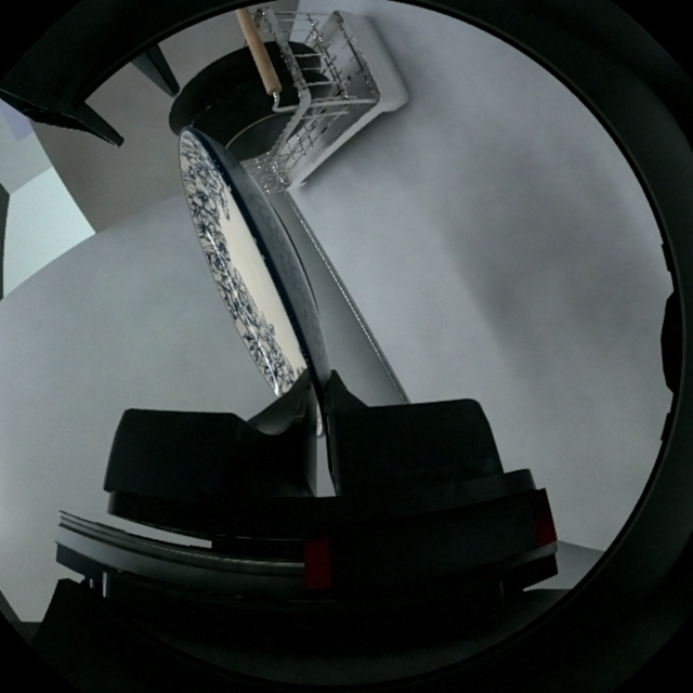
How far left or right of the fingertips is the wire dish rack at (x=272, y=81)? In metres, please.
0.045 to the left
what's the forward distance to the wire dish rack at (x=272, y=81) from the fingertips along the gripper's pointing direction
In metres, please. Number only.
0.241
